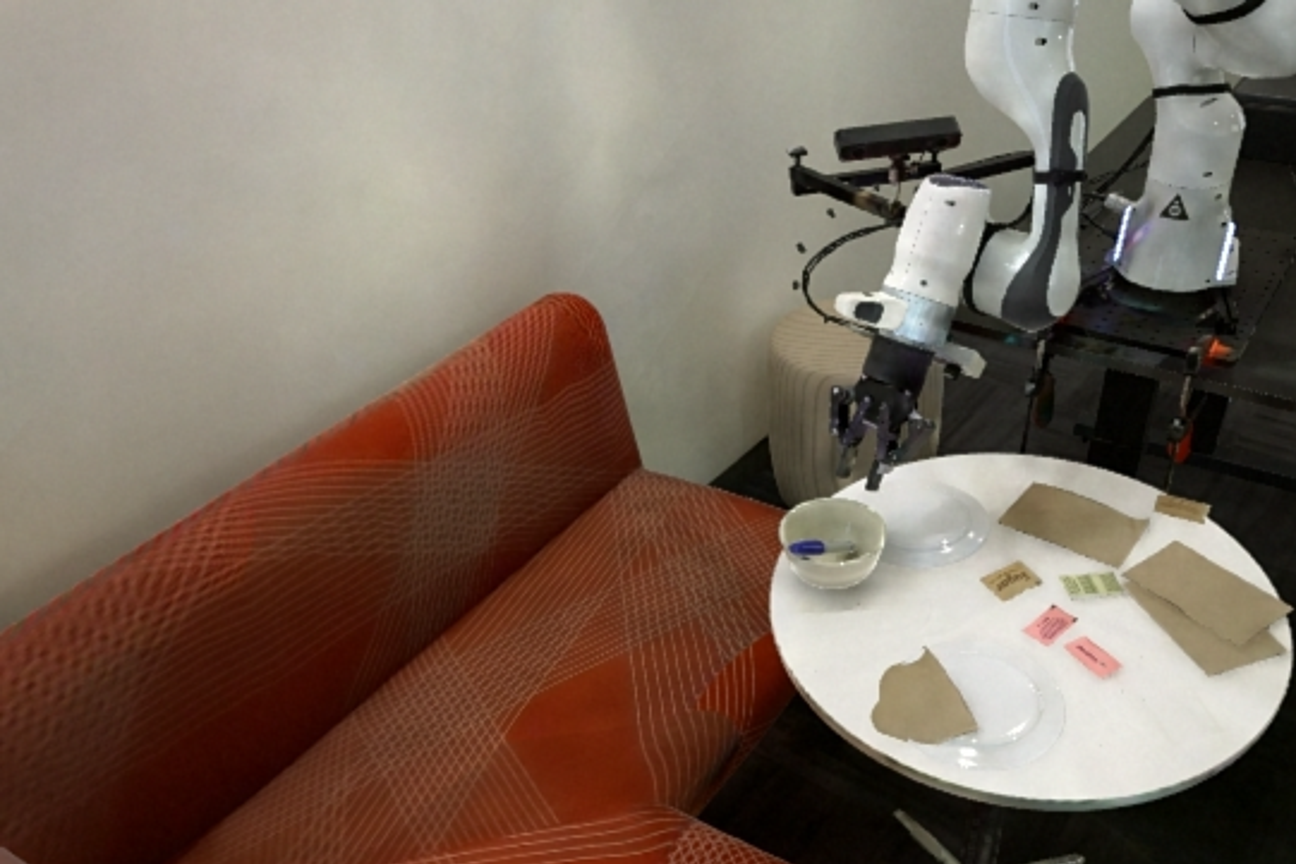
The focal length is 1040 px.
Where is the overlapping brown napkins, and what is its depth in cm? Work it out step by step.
Position in the image: (1179, 582)
Opposite edges: (1150, 557), (1265, 626)
Apparent span = √((1265 - 1150)² + (626 - 557)²) = 134 px
Physical span ≈ 15.8 cm
Distance = focal length × physical span / apparent span = 1040 × 15.8 / 134 = 122.6 cm
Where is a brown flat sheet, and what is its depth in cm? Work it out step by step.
Position in the image: (904, 690)
Opposite edges: (876, 732), (955, 685)
Apparent span = √((955 - 876)² + (732 - 685)²) = 92 px
Physical span ≈ 9.9 cm
Distance = focal length × physical span / apparent span = 1040 × 9.9 / 92 = 111.9 cm
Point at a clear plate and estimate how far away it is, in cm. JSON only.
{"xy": [1014, 680], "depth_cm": 113.7}
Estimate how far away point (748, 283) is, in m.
2.391
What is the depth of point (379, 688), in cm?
154.5
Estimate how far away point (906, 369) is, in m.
1.166
